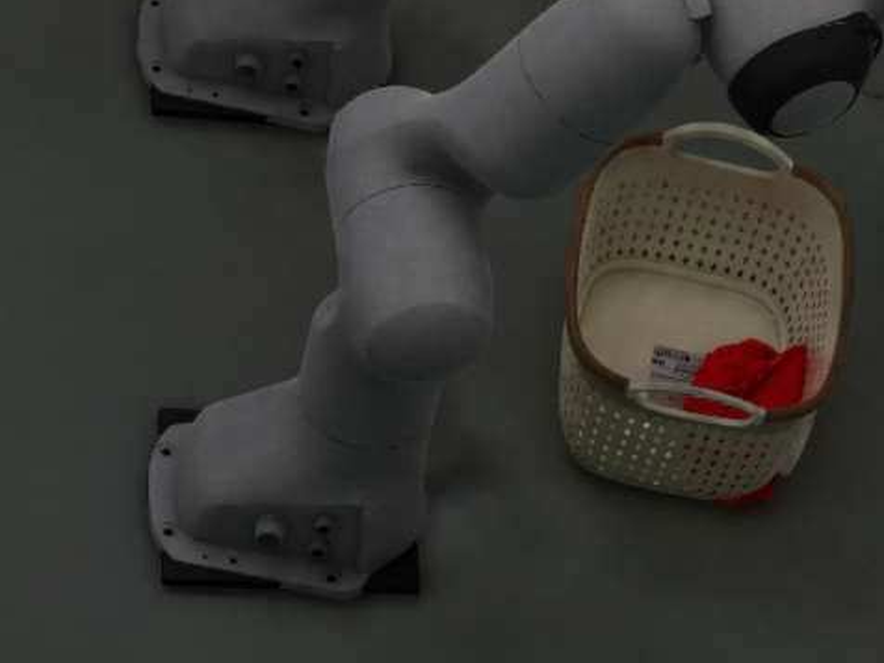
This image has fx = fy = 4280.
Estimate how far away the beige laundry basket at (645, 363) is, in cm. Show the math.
Actual size ~ 32.2 cm
Edge pixels: (695, 497), (721, 122)
Size in the image = sqrt((721 - 695)**2 + (497 - 122)**2) = 376 px
Distance from the camera = focal length * actual size / size in the image = 4280 * 32.2 / 376 = 366.5 cm
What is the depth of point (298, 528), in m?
3.366
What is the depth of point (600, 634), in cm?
343.5
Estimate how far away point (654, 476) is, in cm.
352.1
